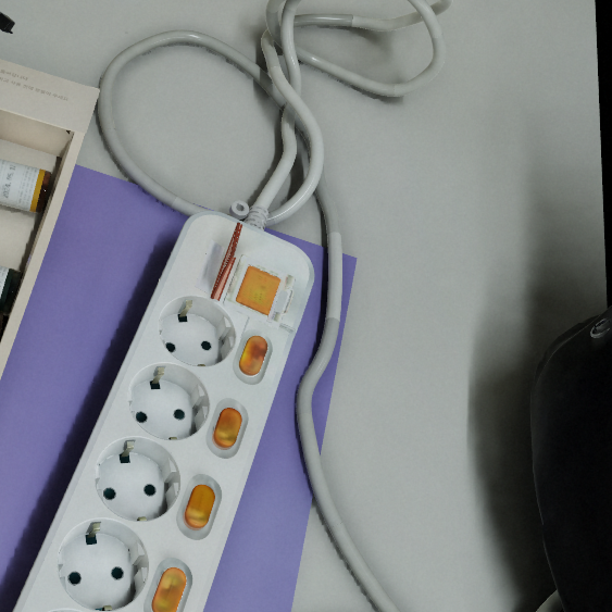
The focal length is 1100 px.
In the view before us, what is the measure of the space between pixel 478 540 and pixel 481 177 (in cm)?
24.5

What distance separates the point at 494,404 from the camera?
2.076ft

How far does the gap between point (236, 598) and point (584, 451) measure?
17.5cm

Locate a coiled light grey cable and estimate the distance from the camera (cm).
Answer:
(287, 97), 66.1 cm

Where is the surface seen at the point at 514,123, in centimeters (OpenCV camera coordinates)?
(14.1, -12.4, 75.8)

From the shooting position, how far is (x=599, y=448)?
1.683ft

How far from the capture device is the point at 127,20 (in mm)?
695

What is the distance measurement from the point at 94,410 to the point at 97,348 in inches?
1.38

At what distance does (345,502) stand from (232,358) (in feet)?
0.317

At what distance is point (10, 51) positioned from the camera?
2.136 feet

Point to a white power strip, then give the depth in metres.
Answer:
(226,332), 0.561 metres

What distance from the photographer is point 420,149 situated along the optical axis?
0.717m

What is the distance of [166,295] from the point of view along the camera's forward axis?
0.549 m

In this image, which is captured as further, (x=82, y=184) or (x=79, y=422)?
(x=82, y=184)

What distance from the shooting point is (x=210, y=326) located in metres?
0.570

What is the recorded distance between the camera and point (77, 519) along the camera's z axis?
477mm

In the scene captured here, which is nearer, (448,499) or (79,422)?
(79,422)

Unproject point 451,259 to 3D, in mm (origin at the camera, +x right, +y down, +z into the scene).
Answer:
(88, -29, 678)
